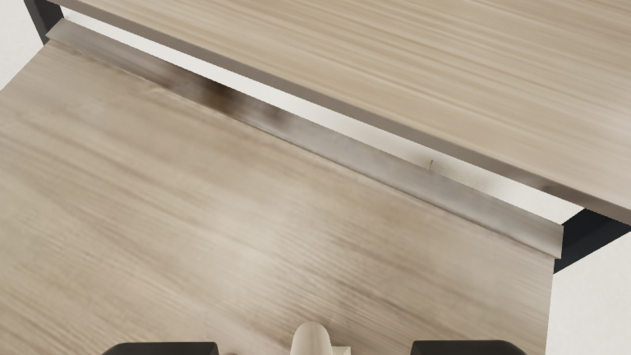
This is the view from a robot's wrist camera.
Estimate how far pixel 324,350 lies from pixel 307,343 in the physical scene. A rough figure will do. 0.01 m or so.
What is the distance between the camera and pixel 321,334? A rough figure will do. Pixel 321,334 sits about 0.16 m away.
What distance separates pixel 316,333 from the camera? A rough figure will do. About 0.16 m.
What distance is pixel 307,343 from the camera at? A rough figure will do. Depth: 0.14 m.
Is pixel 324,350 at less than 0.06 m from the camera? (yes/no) No
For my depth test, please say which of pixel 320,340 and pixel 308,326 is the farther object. The more distant is pixel 308,326.
